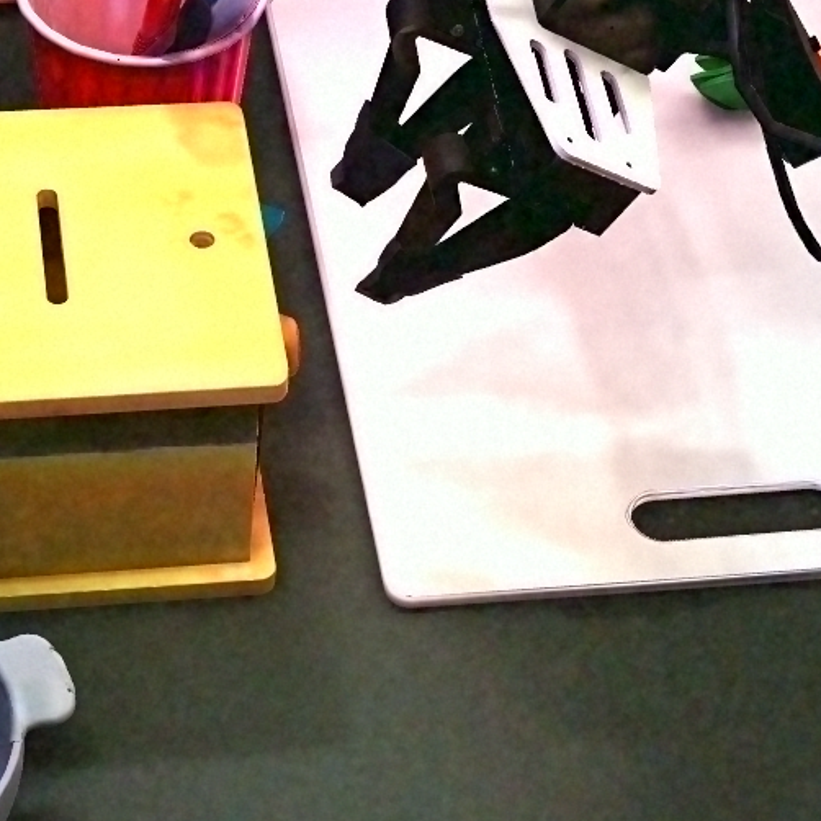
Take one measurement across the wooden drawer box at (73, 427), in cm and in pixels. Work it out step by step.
Actual span ≈ 18.2 cm
Opposite edges: (59, 109), (81, 606)
Apparent span = √((81 - 59)² + (606 - 109)²) = 497 px
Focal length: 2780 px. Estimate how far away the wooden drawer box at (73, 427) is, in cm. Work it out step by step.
Distance = focal length · actual span / apparent span = 2780 · 18.2 / 497 = 101.8 cm
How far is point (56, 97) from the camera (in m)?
1.085
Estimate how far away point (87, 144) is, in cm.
101.2
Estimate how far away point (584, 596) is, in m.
1.020
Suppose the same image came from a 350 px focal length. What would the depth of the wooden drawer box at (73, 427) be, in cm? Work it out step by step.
Distance = focal length · actual span / apparent span = 350 · 18.2 / 497 = 12.8 cm
